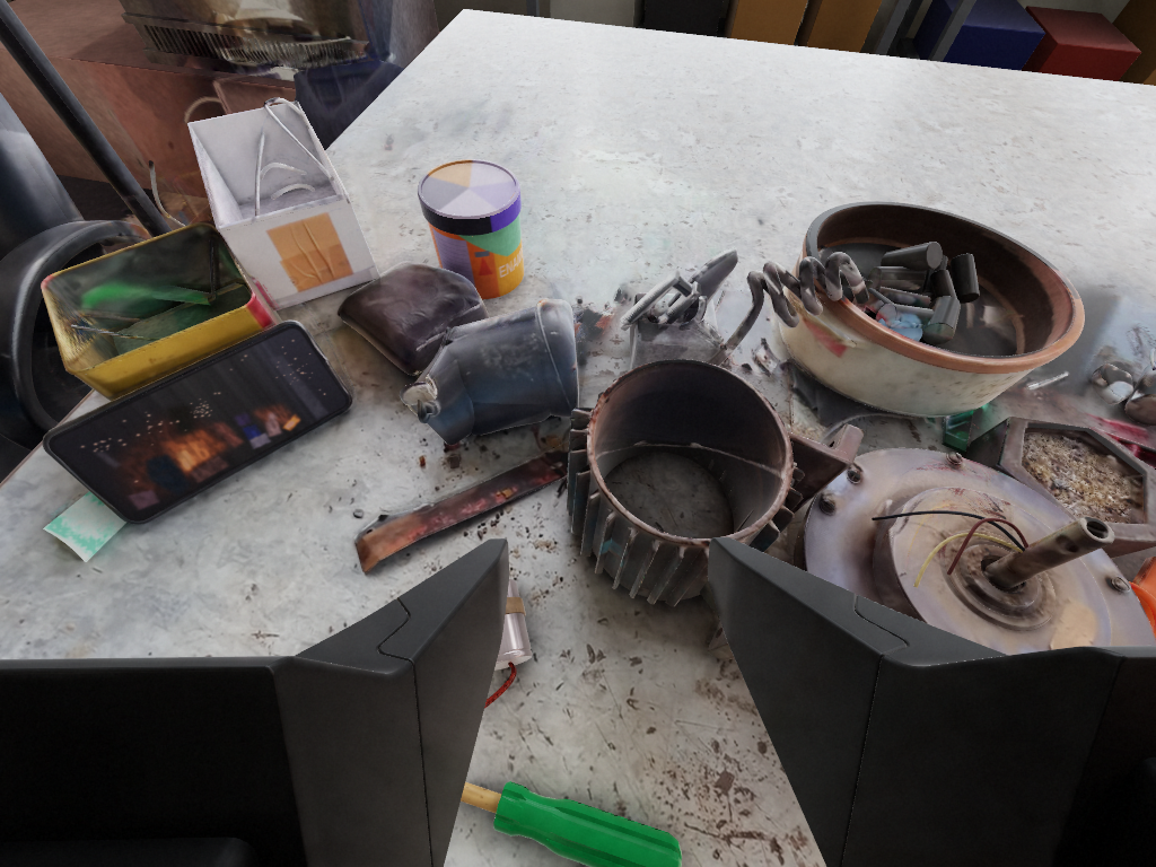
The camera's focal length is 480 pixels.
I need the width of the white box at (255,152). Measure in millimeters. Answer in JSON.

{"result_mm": 96}

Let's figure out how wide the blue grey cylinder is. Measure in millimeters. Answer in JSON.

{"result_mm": 88}

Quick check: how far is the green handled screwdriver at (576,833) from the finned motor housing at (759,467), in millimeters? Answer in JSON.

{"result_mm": 228}

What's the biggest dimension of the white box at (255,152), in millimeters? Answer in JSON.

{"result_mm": 215}

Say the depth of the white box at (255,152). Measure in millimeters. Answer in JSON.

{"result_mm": 469}

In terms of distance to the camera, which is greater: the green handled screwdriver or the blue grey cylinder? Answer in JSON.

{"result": "blue grey cylinder"}

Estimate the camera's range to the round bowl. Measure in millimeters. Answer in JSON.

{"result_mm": 388}

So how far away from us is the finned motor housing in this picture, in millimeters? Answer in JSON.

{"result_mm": 314}

